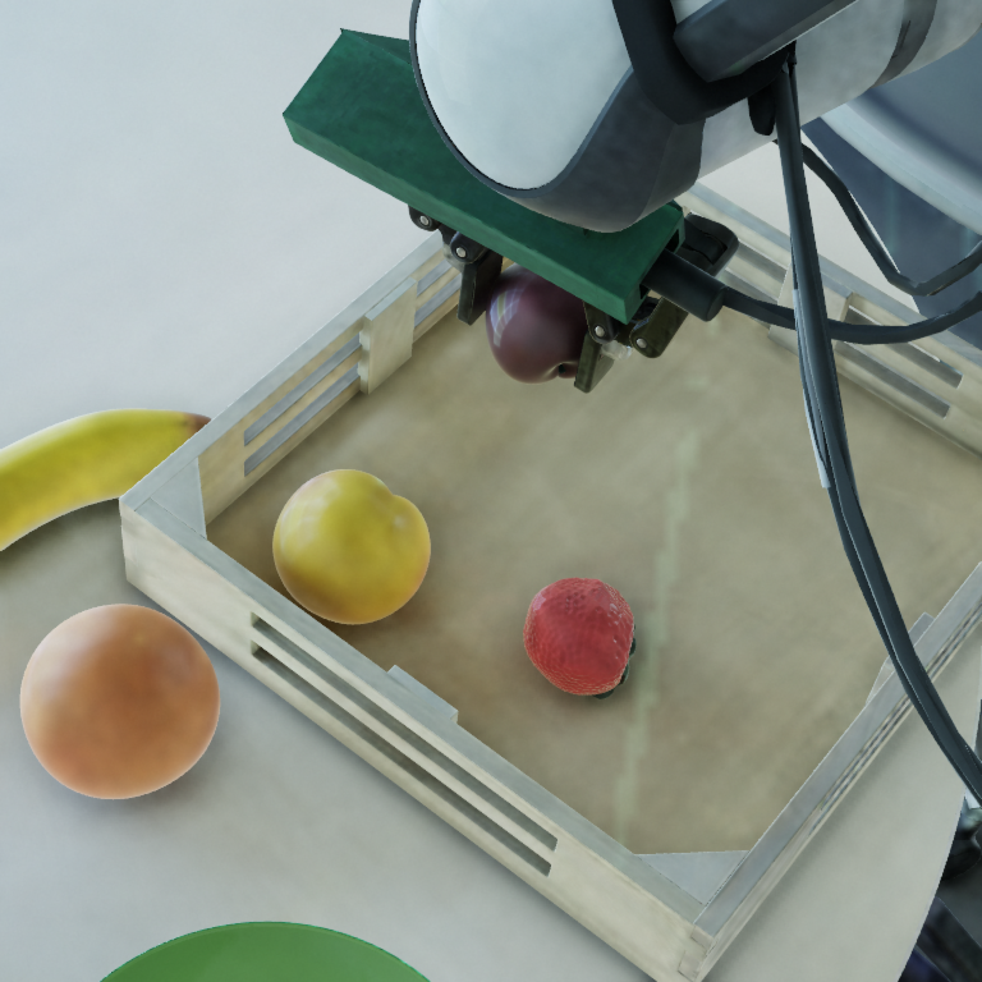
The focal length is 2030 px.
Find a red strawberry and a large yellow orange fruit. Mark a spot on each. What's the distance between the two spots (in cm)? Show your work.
Red strawberry: at (559, 629), depth ≈ 77.9 cm
Large yellow orange fruit: at (349, 559), depth ≈ 77.9 cm
Offset across the image ≈ 8.5 cm
Depth offset = 77.9 - 77.9 = 0.0 cm
Distance = √(offset across the image² + depth offset²) = √(8.5² + 0.0²) = 8.5 cm
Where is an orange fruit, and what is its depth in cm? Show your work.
Location: (86, 720)
Edge pixels: (30, 745), (208, 656)
Apparent size = √((208 - 30)² + (745 - 656)²) = 199 px
Actual size ≈ 7.1 cm
Distance from the camera = focal length × actual size / apparent size = 2030 × 7.1 / 199 = 72.4 cm
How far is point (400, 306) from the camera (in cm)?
86.7
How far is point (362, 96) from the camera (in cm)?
66.8
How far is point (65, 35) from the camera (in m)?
1.020
